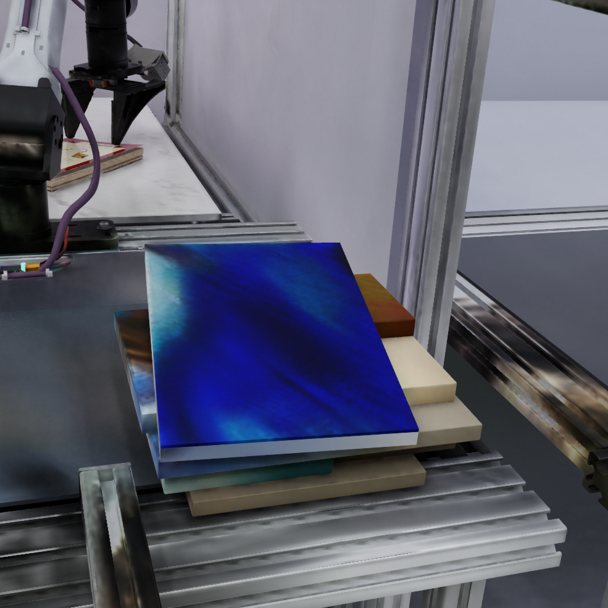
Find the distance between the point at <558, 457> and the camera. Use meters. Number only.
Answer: 2.019
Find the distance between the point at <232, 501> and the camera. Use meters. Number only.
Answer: 0.518
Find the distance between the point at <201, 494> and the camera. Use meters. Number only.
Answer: 0.518
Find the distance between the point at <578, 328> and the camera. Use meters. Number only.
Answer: 0.808
